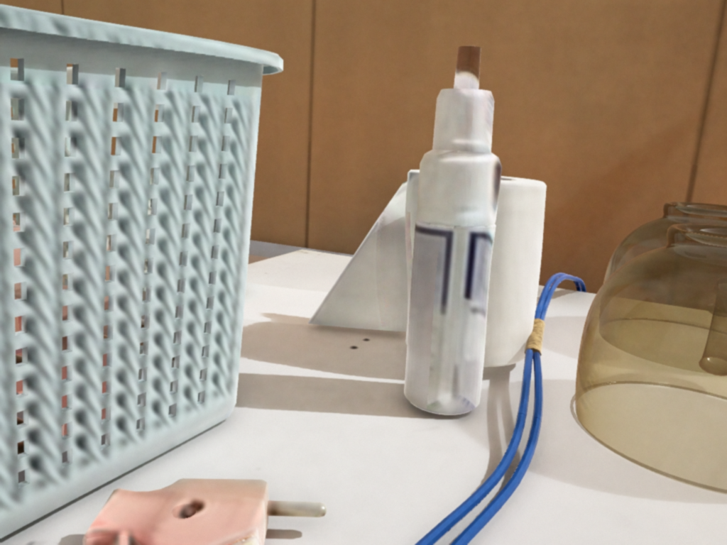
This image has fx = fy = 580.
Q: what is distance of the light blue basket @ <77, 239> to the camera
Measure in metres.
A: 0.158 m.
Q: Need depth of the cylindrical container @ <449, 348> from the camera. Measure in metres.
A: 0.237 m.
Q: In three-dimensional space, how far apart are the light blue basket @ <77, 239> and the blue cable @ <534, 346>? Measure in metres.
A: 0.208 m.
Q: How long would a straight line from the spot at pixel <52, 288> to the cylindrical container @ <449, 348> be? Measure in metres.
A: 0.147 m.
